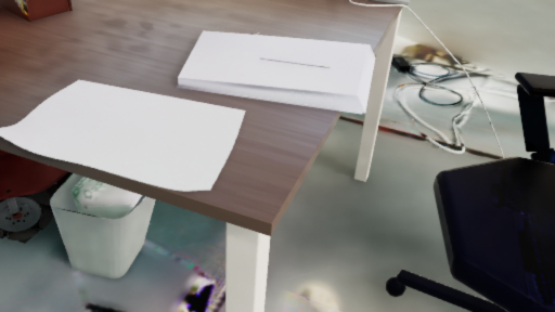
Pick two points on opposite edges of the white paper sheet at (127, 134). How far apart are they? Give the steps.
Real size ≈ 31.7 cm
Opposite edges: (26, 116), (229, 154)
Apparent size = sqrt((229 - 26)^2 + (154 - 116)^2) = 207 px
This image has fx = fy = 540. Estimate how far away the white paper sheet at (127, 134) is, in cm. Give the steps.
Distance from the camera = focal length * real size / apparent size = 540 * 31.7 / 207 = 82.7 cm
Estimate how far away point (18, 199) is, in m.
1.524
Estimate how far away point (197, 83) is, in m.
0.916
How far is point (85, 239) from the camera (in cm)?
144.1
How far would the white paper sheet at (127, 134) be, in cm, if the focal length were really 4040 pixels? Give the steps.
Distance from the camera = focal length * real size / apparent size = 4040 * 31.7 / 207 = 618.7 cm
